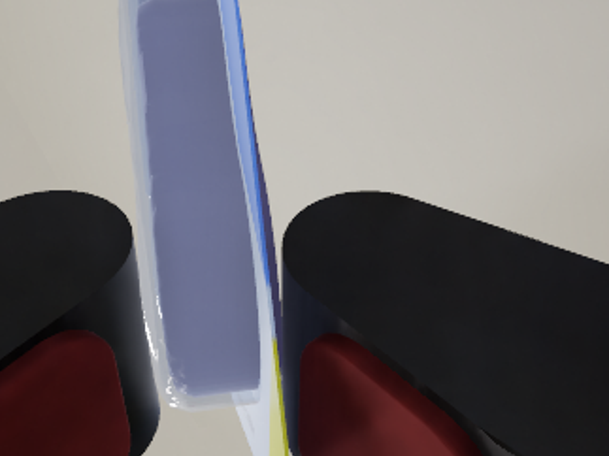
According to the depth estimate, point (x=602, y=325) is 0.088 meters from the camera.
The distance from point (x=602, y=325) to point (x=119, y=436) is 0.066 meters.
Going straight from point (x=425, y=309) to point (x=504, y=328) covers 0.009 meters.
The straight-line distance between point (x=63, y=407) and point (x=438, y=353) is 0.046 meters.
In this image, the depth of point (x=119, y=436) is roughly 0.104 meters.
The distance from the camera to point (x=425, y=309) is 0.089 meters.
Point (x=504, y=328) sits 0.087 meters from the camera.
